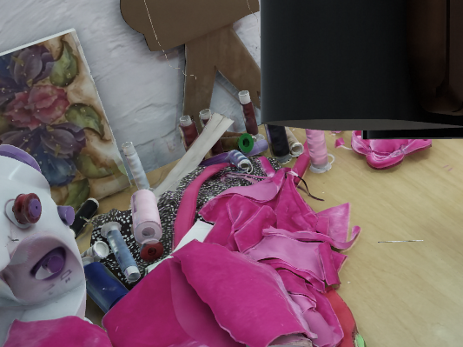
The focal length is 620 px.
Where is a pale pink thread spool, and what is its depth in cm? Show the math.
Position in the image: (144, 230)
Edges: (132, 218), (158, 213)
Size in the image = sqrt((158 - 132)^2 + (218 - 213)^2) = 26 px
Actual size ≈ 2.4 cm
Distance from the camera = focal length * actual size / size in the image = 620 * 2.4 / 26 = 57.2 cm
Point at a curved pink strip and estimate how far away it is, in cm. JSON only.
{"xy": [182, 213], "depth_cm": 56.5}
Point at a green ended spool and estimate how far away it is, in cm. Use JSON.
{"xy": [241, 143], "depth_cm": 67.4}
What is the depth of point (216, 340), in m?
0.45
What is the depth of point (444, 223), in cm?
53.2
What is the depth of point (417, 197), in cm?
56.9
